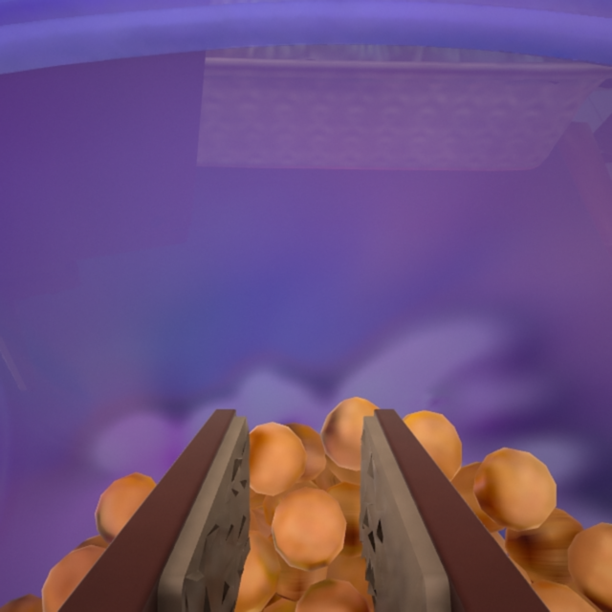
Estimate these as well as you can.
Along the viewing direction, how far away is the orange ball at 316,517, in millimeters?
roughly 96mm

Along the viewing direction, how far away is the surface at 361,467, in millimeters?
roughly 72mm

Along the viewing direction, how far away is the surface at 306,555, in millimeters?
roughly 94mm

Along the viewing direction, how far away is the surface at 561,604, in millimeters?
roughly 85mm

